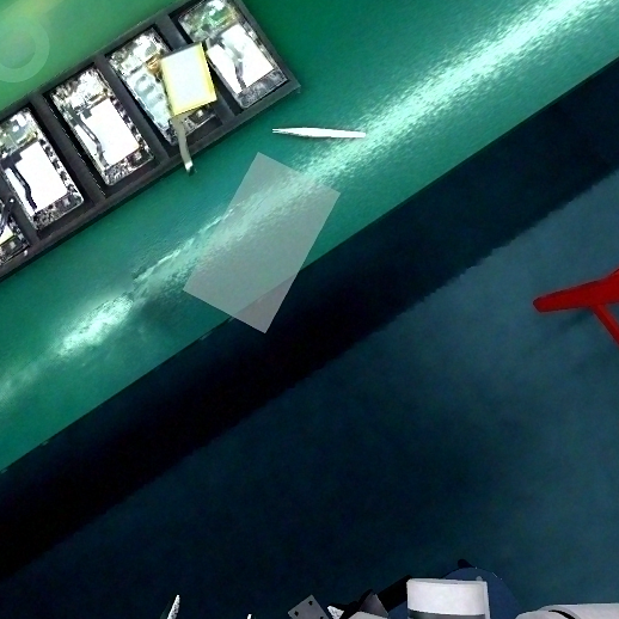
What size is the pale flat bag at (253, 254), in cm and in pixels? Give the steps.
Physical size ≈ 20.6 cm
Edges: (223, 311), (298, 172)
Size in pixels = √((298 - 223)² + (311 - 172)²) = 158 px
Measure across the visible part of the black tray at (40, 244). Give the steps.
Physical size ≈ 20.2 cm
Edges: (61, 71), (139, 194)
Size in pixels = √((139 - 61)² + (194 - 71)²) = 146 px
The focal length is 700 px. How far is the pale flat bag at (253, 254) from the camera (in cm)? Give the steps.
Distance = focal length · physical size / size in pixels = 700 · 20.6 / 158 = 91.3 cm
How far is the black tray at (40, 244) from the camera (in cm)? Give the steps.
Distance = focal length · physical size / size in pixels = 700 · 20.2 / 146 = 96.8 cm
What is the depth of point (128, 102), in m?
0.926
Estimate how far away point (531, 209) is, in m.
1.599
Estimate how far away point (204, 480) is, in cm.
159.6
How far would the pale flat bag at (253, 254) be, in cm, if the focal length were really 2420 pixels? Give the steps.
Distance = focal length · physical size / size in pixels = 2420 · 20.6 / 158 = 315.5 cm
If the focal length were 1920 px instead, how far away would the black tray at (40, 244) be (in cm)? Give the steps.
Distance = focal length · physical size / size in pixels = 1920 · 20.2 / 146 = 265.6 cm
